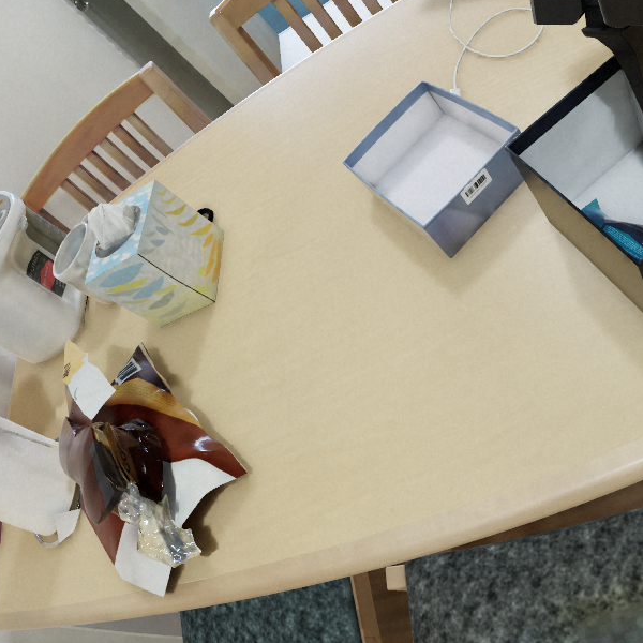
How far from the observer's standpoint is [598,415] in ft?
1.303

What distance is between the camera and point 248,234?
2.490ft

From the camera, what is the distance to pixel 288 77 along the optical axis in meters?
0.886

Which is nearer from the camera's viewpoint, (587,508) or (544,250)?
(544,250)

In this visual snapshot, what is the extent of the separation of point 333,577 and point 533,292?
30.2 cm

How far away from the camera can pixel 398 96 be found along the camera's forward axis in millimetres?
696

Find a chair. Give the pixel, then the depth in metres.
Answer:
[263,633], 0.840 metres

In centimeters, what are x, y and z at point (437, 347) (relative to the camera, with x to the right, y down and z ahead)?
(10.1, 2.3, 51.1)

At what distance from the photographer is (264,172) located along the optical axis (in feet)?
2.628

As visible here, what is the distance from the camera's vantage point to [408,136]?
62.6 centimetres

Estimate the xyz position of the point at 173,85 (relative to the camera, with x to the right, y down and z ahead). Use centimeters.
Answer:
(-31.1, -46.0, 110.5)

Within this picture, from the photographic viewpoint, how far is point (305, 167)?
0.745 meters

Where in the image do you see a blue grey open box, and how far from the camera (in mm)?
[425,162], 612 mm

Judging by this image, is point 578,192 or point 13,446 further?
point 13,446

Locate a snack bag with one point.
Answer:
(117, 468)

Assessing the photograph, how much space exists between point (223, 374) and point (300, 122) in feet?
1.206

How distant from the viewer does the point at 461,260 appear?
533 mm

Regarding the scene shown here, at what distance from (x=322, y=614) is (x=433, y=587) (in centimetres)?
18.4

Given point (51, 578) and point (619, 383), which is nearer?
point (619, 383)

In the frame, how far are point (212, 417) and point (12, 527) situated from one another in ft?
1.676
